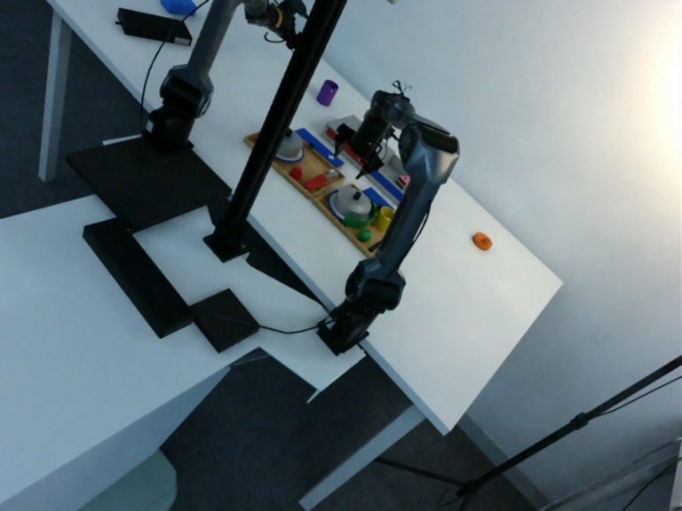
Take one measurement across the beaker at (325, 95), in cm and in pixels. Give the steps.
Physical size ~ 8.1 cm
Endpoints: (321, 104), (333, 81)
Size in pixels = sqrt((333 - 321)**2 + (104 - 81)**2) = 26 px
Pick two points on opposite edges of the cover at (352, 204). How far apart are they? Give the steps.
Physical size ~ 9.3 cm
Endpoints: (336, 193), (367, 214)
Size in pixels = sqrt((367 - 336)**2 + (214 - 193)**2) = 37 px
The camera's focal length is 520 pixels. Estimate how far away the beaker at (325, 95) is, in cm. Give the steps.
Distance = focal length * physical size / size in pixels = 520 * 8.1 / 26 = 162.0 cm
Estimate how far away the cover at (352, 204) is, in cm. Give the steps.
Distance = focal length * physical size / size in pixels = 520 * 9.3 / 37 = 130.7 cm
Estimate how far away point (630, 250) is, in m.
1.47
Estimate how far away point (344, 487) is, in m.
1.66
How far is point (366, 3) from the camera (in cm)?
170.7
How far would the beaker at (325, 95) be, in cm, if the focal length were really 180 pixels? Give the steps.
Distance = focal length * physical size / size in pixels = 180 * 8.1 / 26 = 56.1 cm
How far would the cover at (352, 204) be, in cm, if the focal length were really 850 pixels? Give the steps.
Distance = focal length * physical size / size in pixels = 850 * 9.3 / 37 = 213.6 cm
